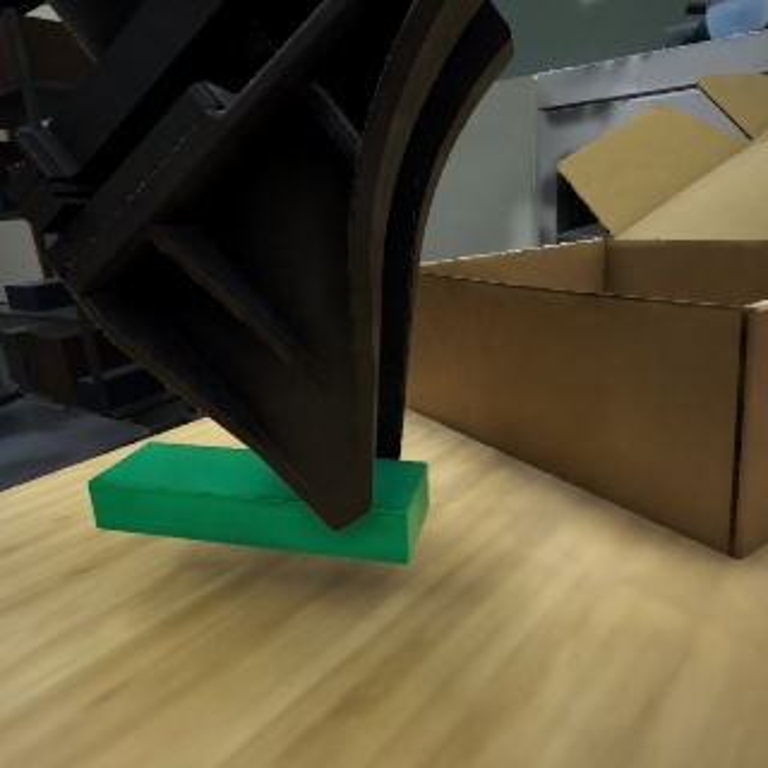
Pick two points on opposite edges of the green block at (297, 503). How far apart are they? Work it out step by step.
True size ≈ 9.2 cm
Edges: (89, 487), (427, 513)
Size in pixels = sqrt((427 - 89)^2 + (513 - 487)^2) = 339 px
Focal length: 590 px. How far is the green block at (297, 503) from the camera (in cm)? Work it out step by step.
Depth = focal length * true size / size in pixels = 590 * 9.2 / 339 = 16.0 cm
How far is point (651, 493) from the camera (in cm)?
18.0
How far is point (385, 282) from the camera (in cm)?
15.7
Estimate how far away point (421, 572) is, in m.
0.17
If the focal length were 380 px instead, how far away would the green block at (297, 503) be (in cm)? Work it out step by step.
Depth = focal length * true size / size in pixels = 380 * 9.2 / 339 = 10.3 cm
